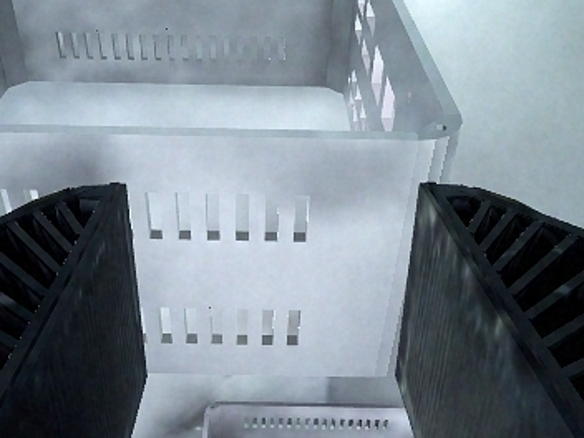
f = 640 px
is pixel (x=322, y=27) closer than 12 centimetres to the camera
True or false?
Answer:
False.
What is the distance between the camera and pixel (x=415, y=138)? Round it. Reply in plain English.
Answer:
Its depth is about 10 centimetres.
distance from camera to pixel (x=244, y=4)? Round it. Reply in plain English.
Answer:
Somewhere near 22 centimetres.
